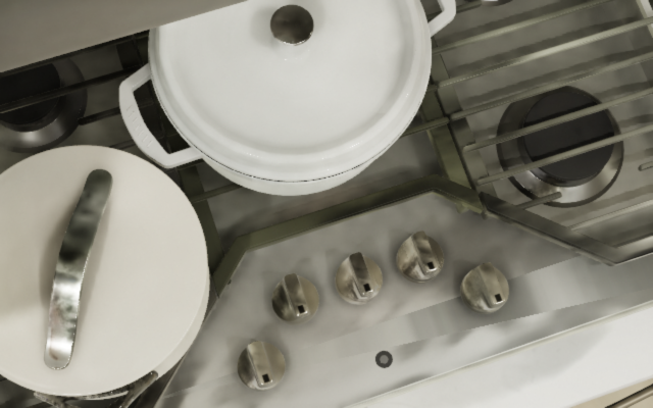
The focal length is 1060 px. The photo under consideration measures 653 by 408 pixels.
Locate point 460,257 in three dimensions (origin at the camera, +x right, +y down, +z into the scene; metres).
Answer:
(0.130, 0.052, 1.022)

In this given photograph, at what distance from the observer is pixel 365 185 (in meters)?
1.046

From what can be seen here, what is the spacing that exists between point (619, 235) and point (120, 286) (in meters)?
0.497

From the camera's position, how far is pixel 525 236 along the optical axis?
1.031 metres

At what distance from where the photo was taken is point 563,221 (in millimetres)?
1056

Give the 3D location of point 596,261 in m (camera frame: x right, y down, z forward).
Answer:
(0.263, 0.056, 1.028)

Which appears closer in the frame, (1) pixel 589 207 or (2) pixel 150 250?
(2) pixel 150 250

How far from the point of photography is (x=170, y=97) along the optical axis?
0.873 m

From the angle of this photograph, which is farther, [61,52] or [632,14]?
[632,14]

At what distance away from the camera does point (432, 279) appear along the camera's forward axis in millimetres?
1015

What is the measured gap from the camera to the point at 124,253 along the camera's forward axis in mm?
845

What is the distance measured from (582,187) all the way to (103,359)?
50.6cm

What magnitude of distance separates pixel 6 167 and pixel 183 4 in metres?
0.863

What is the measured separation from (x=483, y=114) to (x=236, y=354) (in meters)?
0.350

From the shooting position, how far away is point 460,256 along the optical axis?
1023 millimetres

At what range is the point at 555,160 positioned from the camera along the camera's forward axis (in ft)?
3.310

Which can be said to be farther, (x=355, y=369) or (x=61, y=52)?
(x=355, y=369)
